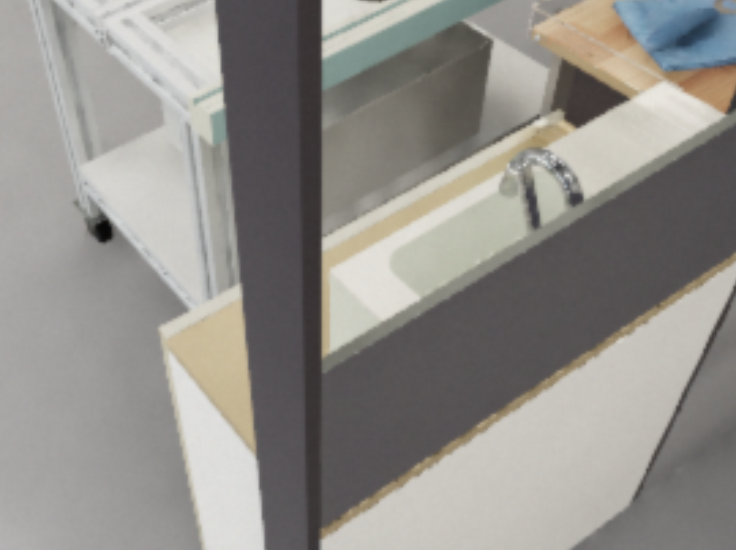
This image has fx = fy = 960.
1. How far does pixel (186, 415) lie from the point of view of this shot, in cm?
82.7 cm
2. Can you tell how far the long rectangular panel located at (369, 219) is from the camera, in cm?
86.6 cm
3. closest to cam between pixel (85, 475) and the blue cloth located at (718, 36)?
the blue cloth located at (718, 36)
